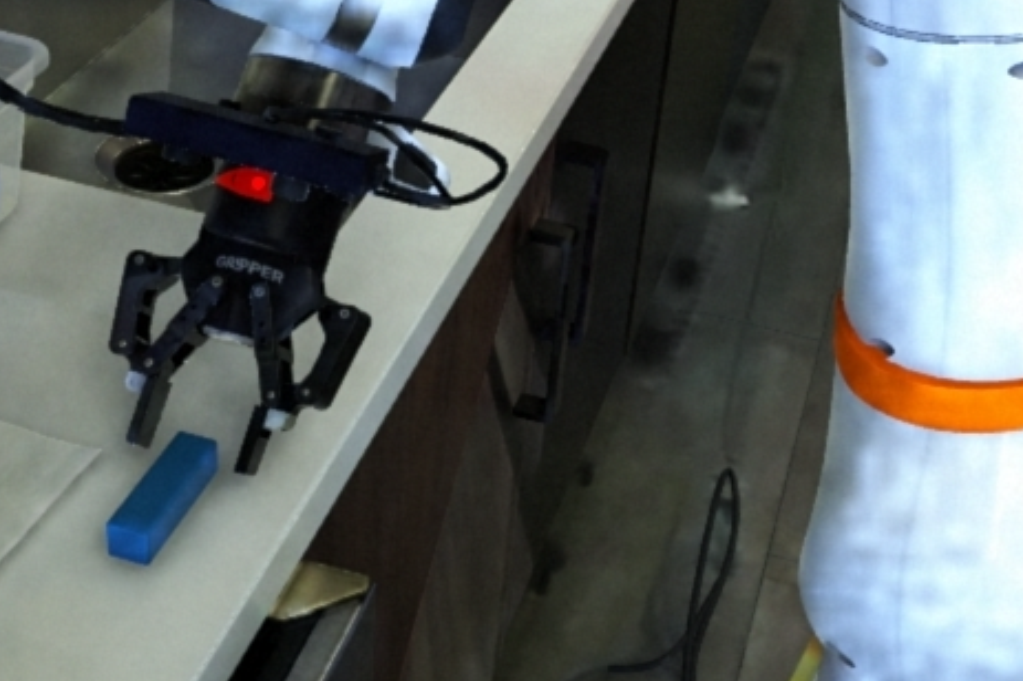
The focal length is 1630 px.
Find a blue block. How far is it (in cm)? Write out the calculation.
Location: (127, 525)
Endpoints: (118, 556), (207, 437)
Size in pixels = √((207 - 118)² + (556 - 437)²) = 149 px
Real size ≈ 7.9 cm
Distance from the camera = focal length × real size / size in pixels = 1630 × 7.9 / 149 = 86.4 cm
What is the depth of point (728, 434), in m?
2.290
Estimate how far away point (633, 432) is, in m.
2.266
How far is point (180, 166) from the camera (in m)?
1.489
